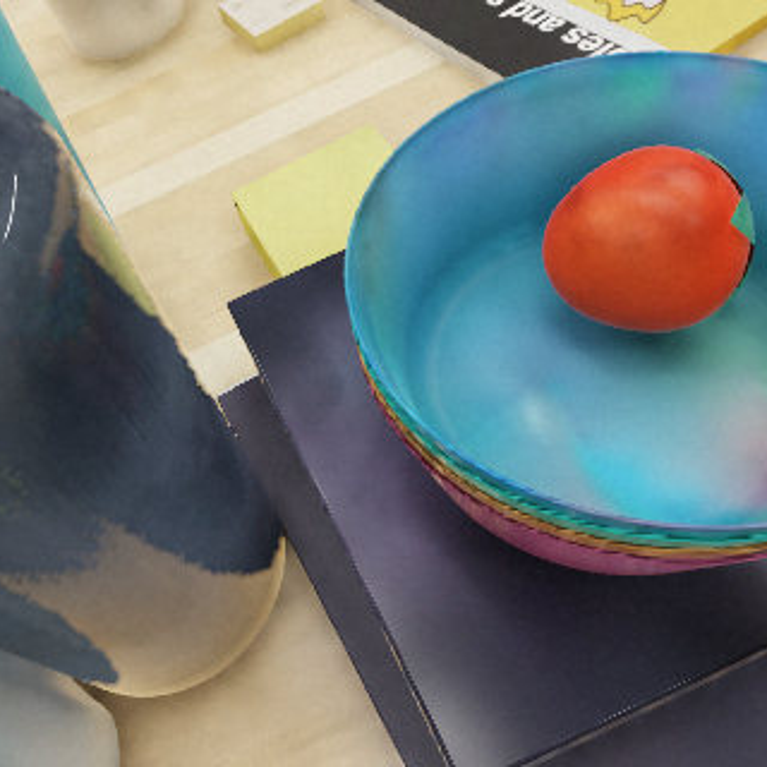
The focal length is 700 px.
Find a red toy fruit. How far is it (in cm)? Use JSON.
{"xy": [643, 267], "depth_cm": 15.4}
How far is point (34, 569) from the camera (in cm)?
13.2
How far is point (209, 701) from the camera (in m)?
0.230
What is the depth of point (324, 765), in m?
0.214
